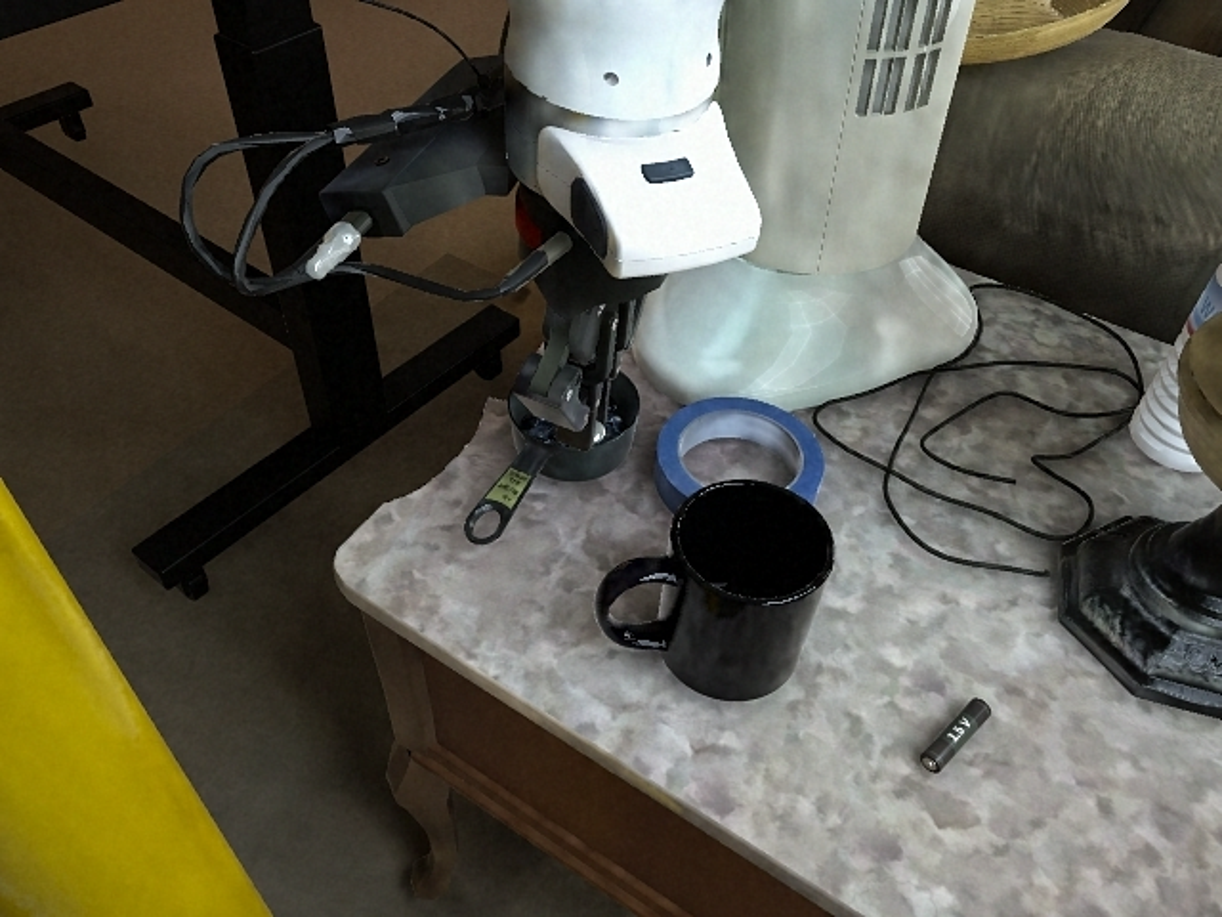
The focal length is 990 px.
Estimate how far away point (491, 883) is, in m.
1.004
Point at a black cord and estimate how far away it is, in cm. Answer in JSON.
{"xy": [1043, 535], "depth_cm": 61.9}
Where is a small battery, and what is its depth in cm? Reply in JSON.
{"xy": [974, 717], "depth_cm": 52.1}
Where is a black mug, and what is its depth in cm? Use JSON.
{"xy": [728, 551], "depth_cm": 55.9}
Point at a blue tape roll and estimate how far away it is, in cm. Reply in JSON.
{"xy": [678, 442], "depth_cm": 63.6}
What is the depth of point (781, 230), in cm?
66.5
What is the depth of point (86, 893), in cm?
27.2
